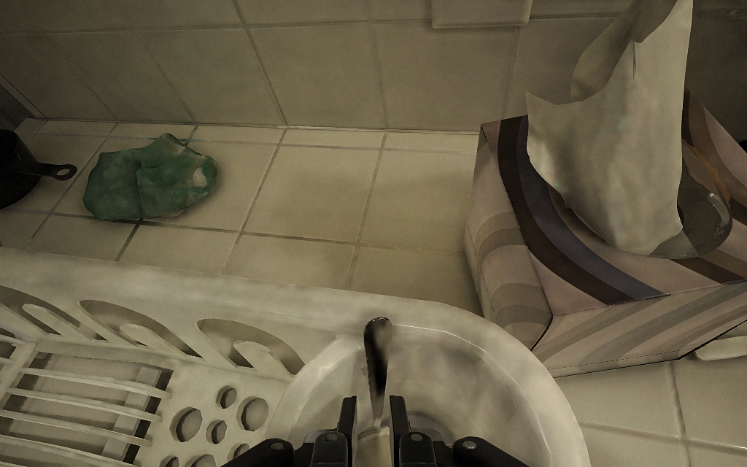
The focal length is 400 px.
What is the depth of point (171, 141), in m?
0.414
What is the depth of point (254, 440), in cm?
25.4
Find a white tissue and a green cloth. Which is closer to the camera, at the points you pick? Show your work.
White tissue: at (632, 128), depth ≈ 13.4 cm
Green cloth: at (155, 186), depth ≈ 38.5 cm
Depths: 13.4 < 38.5
Closer to the camera: white tissue
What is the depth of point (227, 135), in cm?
43.9
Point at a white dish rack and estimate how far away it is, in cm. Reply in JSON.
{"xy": [432, 366], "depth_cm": 19.3}
